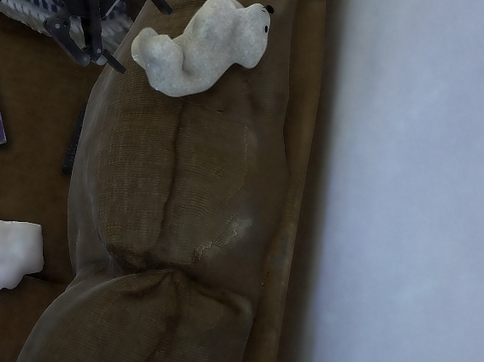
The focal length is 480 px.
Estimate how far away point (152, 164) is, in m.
0.610
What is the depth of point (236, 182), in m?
0.600
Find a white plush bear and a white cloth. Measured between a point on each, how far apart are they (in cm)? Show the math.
White plush bear: pixel (223, 28), depth ≈ 57.2 cm
White cloth: pixel (10, 242), depth ≈ 93.4 cm
Gap in the image plane ≈ 47.4 cm
Depth gap = 93.4 - 57.2 = 36.2 cm
Distance = sqrt(gap in the image plane^2 + depth gap^2) = sqrt(47.4^2 + 36.2^2) = 59.6 cm
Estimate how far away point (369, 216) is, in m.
0.437
